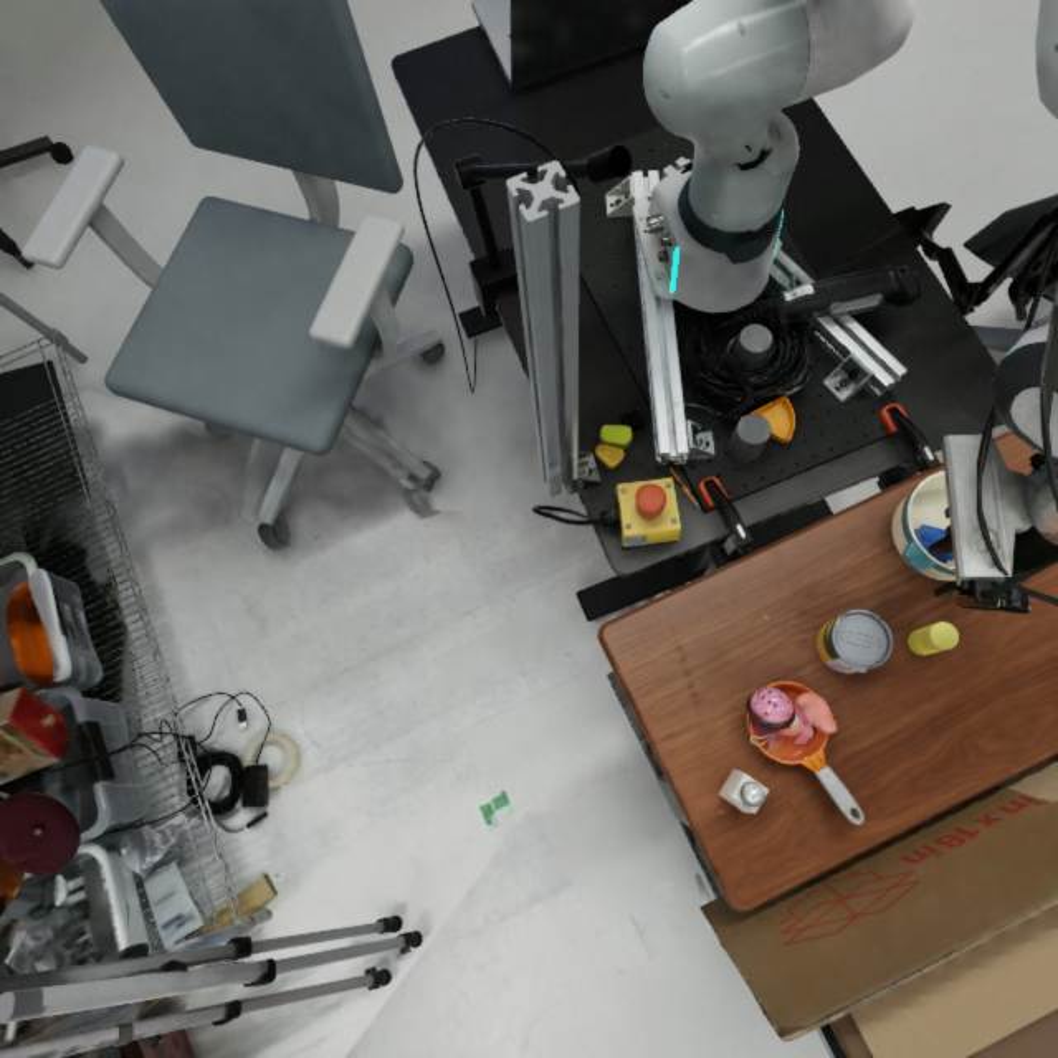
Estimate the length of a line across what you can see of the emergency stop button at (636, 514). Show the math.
Actual size ≈ 10.0 cm
Opposite edges: (600, 520), (677, 509)
Size in pixels = sqrt((677 - 600)^2 + (520 - 509)^2) = 78 px
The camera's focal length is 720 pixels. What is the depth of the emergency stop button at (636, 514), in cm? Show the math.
Depth = focal length * actual size / size in pixels = 720 * 10.0 / 78 = 92.3 cm
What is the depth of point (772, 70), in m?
0.632
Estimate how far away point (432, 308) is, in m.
1.900
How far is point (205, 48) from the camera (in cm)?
112.5
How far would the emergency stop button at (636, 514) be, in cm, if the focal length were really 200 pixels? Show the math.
Depth = focal length * actual size / size in pixels = 200 * 10.0 / 78 = 25.6 cm
